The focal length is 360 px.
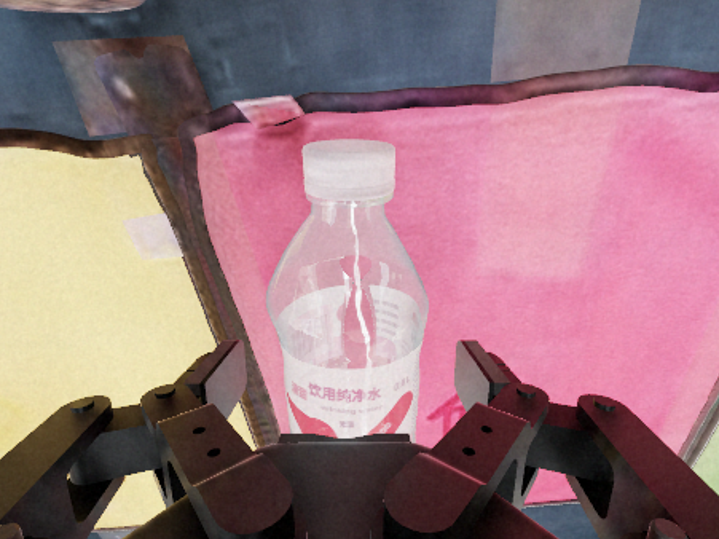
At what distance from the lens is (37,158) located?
0.531 feet

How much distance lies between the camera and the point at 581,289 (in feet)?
0.625

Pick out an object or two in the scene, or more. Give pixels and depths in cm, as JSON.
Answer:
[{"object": "water bottle", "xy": [340, 299], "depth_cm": 12.5}]

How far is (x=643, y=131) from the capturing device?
15.7 centimetres

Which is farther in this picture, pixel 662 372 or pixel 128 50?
pixel 662 372

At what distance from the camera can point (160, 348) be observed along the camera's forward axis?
0.686ft

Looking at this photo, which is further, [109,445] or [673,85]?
[673,85]

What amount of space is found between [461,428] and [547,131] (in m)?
0.136

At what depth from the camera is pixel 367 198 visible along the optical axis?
12.0 centimetres

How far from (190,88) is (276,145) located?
0.039 m

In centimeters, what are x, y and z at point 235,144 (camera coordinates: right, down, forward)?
(-5.3, -5.3, 15.9)

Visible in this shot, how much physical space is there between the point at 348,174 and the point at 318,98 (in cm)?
5.4

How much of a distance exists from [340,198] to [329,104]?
0.180 feet

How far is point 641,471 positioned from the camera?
0.070m

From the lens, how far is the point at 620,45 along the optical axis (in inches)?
5.72

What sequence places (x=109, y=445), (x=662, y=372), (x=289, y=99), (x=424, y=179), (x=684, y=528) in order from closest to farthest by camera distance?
(x=684, y=528) → (x=109, y=445) → (x=289, y=99) → (x=424, y=179) → (x=662, y=372)

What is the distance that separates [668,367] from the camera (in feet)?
0.710

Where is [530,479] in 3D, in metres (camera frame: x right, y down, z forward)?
(0.046, 0.056, 0.093)
